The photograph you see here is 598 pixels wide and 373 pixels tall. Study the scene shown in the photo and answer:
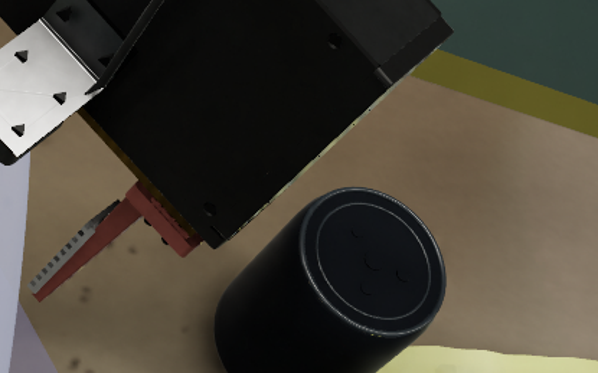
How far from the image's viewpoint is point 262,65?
46.5cm

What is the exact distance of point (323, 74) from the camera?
0.457 meters

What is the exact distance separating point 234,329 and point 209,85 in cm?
23.9

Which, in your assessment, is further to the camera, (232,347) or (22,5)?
(232,347)

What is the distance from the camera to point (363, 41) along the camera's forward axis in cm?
45.1

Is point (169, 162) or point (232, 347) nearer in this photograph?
point (169, 162)

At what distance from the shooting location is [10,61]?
0.485m

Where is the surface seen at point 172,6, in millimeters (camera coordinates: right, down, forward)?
(-35, -50, 472)

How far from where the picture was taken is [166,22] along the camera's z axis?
18.70 inches

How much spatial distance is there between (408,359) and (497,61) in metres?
1.262

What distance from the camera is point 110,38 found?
19.06 inches

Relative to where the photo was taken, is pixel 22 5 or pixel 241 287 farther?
pixel 241 287

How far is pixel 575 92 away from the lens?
2021mm

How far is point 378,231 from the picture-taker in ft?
2.230

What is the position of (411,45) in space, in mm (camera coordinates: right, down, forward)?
(31, -39, 464)

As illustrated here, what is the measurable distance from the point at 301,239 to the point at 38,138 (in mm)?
196

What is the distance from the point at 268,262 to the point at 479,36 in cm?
135.0
